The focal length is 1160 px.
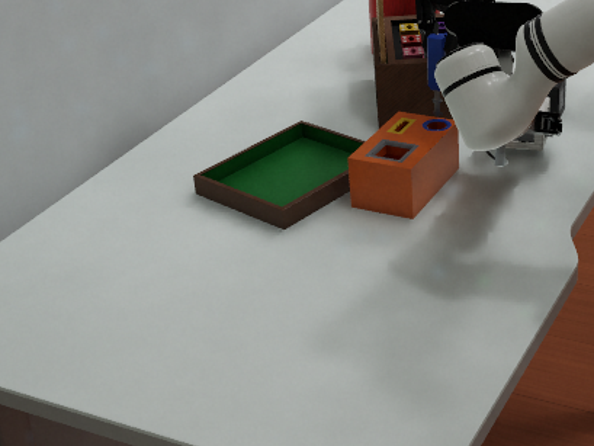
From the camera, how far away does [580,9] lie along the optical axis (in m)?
0.93

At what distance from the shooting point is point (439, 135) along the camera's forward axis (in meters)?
1.25

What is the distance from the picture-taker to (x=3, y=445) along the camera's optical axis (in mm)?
1185

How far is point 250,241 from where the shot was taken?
3.972ft

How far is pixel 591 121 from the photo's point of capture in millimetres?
1393

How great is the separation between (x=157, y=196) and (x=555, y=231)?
44.5cm

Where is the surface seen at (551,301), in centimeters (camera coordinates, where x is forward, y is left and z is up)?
(106.8, -23.6, -7.3)

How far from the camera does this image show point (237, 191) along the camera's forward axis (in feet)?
4.13

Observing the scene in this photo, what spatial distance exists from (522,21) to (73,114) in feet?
1.71

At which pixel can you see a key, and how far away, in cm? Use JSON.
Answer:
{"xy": [436, 53], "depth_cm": 123.5}

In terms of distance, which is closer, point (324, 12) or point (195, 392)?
point (195, 392)

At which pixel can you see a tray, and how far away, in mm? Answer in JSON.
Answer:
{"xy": [305, 163], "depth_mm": 1345}

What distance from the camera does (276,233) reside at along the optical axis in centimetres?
122.2

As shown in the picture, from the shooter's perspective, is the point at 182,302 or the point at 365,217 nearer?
the point at 182,302

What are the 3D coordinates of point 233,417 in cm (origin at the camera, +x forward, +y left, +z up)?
(96.3, 5.2, -16.0)

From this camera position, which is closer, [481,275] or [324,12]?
[481,275]

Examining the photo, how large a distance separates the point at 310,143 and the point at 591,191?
34.4 cm

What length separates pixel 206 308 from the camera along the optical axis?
3.636ft

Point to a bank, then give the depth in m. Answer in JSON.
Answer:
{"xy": [405, 147], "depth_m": 1.240}

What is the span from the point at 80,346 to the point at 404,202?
36.7 cm
